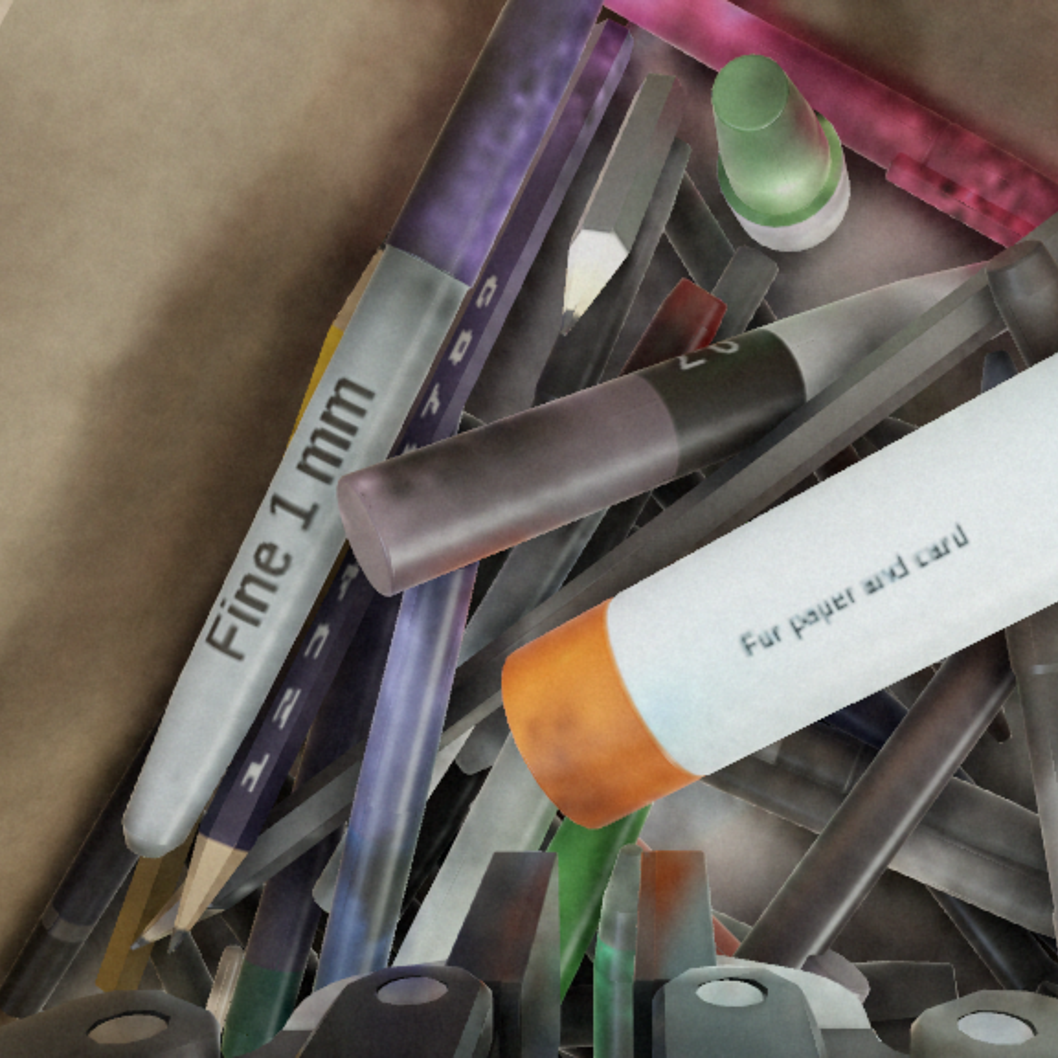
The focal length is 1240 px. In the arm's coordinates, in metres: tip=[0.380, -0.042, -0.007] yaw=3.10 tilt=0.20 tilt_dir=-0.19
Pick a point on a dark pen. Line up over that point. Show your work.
Dark pen: pixel (1053, 630)
Spot straight below the gripper: (635, 897)
Offset right in the picture ≈ 0.050 m
Offset up in the picture ≈ 0.034 m
Picture right, in the arm's axes = (cos(yaw), sin(yaw)) = (cos(3.10), sin(3.10)) = (-0.999, 0.042)
Picture up, in the arm's axes = (-sin(yaw), cos(yaw)) = (-0.042, -0.999)
Move = offset right · picture right + offset up · picture up = 0.050 · (-0.999, 0.042) + 0.034 · (-0.042, -0.999) = (-0.051, -0.032) m
New position = tip + move = (0.380, -0.042) + (-0.051, -0.032) = (0.329, -0.074) m
Length of the move = √((-0.051)² + (-0.032)²) = 0.060 m
Already lined up (within 0.02 m)? 0.060 ≥ 0.02, so no
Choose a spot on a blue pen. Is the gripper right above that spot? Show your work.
Blue pen: pixel (368, 856)
Spot straight below the gripper: (635, 897)
Offset right in the picture ≈ -0.033 m
Offset up in the picture ≈ 0.005 m
Picture right, in the arm's axes = (cos(yaw), sin(yaw)) = (cos(3.10), sin(3.10)) = (-0.999, 0.042)
Picture up, in the arm's axes = (-sin(yaw), cos(yaw)) = (-0.042, -0.999)
Move = offset right · picture right + offset up · picture up = -0.033 · (-0.999, 0.042) + 0.005 · (-0.042, -0.999) = (0.033, -0.006) m
New position = tip + move = (0.380, -0.042) + (0.033, -0.006) = (0.413, -0.048) m
Length of the move = √(0.033² + (-0.006)²) = 0.034 m
Lined up (within 0.02 m)? 0.034 ≥ 0.02, so no
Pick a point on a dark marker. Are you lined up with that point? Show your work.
Dark marker: pixel (660, 419)
Spot straight below the gripper: (635, 897)
Offset right in the picture ≈ 0.005 m
Offset up in the picture ≈ 0.058 m
Picture right, in the arm's axes = (cos(yaw), sin(yaw)) = (cos(3.10), sin(3.10)) = (-0.999, 0.042)
Picture up, in the arm's axes = (-sin(yaw), cos(yaw)) = (-0.042, -0.999)
Move = offset right · picture right + offset up · picture up = 0.005 · (-0.999, 0.042) + 0.058 · (-0.042, -0.999) = (-0.007, -0.058) m
New position = tip + move = (0.380, -0.042) + (-0.007, -0.058) = (0.373, -0.100) m
Length of the move = √((-0.007)² + (-0.058)²) = 0.058 m
Lined up (within 0.02 m)? 0.058 ≥ 0.02, so no
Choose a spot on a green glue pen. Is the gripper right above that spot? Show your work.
Green glue pen: pixel (779, 147)
Spot straight below the gripper: (635, 897)
Offset right in the picture ≈ 0.018 m
Offset up in the picture ≈ 0.092 m
Picture right, in the arm's axes = (cos(yaw), sin(yaw)) = (cos(3.10), sin(3.10)) = (-0.999, 0.042)
Picture up, in the arm's axes = (-sin(yaw), cos(yaw)) = (-0.042, -0.999)
Move = offset right · picture right + offset up · picture up = 0.018 · (-0.999, 0.042) + 0.092 · (-0.042, -0.999) = (-0.022, -0.091) m
New position = tip + move = (0.380, -0.042) + (-0.022, -0.091) = (0.358, -0.133) m
Length of the move = √((-0.022)² + (-0.091)²) = 0.094 m
Lined up (within 0.02 m)? 0.094 ≥ 0.02, so no
